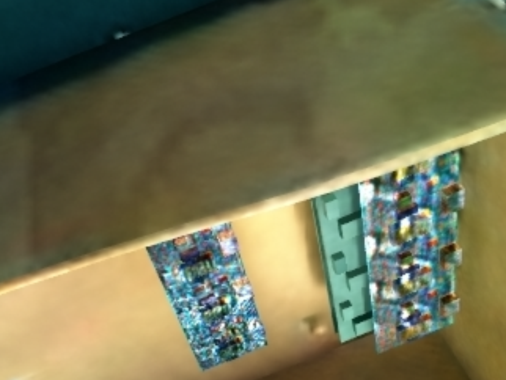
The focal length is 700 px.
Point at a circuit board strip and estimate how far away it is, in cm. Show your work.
Position in the image: (208, 319)
Edge pixels: (174, 309), (246, 277)
Span in the image = √((246 - 174)² + (309 - 277)²) = 79 px
Real span ≈ 3.0 cm
Depth = focal length · real span / span in the image = 700 · 3.0 / 79 = 26.6 cm
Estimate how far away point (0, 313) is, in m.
0.247
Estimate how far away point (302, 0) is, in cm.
18.0
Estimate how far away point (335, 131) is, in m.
0.143
